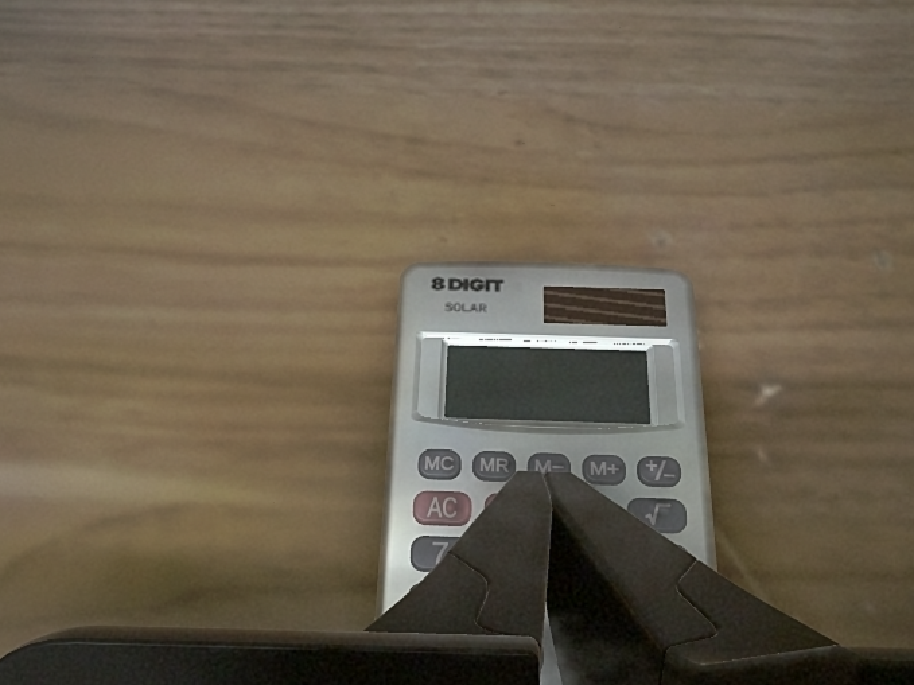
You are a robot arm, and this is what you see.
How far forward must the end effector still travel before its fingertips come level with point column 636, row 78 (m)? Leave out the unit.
0.079
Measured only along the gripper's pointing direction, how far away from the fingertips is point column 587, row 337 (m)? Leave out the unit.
0.030
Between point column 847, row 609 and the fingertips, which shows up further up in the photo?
the fingertips
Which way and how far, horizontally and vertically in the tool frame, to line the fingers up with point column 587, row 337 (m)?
right: 0.011, then up: 0.019
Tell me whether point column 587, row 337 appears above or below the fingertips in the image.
above
